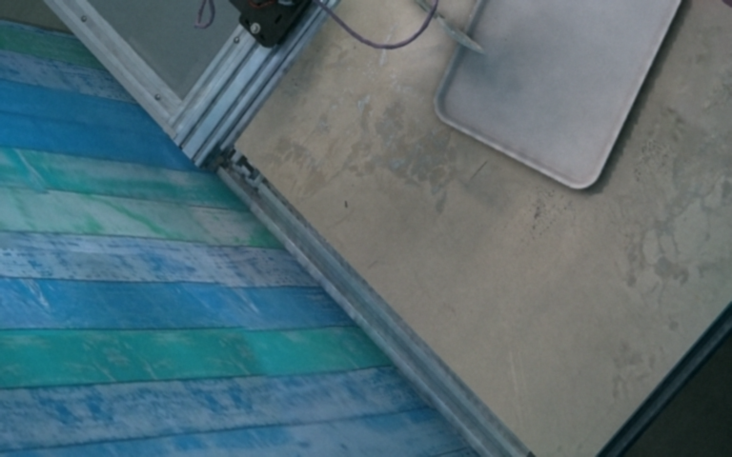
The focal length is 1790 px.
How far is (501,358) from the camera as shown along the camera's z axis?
2364mm

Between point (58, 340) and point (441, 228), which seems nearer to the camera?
point (58, 340)

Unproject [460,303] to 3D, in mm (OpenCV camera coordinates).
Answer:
(127, 100, 2398)

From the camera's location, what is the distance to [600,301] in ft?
7.54

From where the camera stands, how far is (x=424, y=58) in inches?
96.11

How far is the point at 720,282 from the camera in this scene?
222.4 centimetres

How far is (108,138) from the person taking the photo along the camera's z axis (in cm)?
248.3

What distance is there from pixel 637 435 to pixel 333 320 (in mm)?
456

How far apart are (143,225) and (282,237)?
31.1 cm

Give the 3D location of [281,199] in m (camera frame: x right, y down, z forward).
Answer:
(-0.121, -0.042, 2.569)

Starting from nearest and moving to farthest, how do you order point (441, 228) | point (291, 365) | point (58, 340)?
point (58, 340) → point (291, 365) → point (441, 228)

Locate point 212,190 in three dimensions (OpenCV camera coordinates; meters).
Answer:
(-0.222, -0.054, 2.578)

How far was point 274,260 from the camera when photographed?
8.259 feet

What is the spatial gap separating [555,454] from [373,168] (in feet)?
1.54

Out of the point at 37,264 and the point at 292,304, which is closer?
the point at 37,264

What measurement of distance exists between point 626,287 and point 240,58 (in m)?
0.68

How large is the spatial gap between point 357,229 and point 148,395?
601 mm

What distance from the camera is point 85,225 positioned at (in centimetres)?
220.5

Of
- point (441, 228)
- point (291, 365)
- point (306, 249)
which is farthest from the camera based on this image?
point (306, 249)

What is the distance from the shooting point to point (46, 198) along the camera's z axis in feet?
7.20

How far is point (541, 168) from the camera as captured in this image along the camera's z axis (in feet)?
7.66

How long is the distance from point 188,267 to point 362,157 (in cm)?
32.2
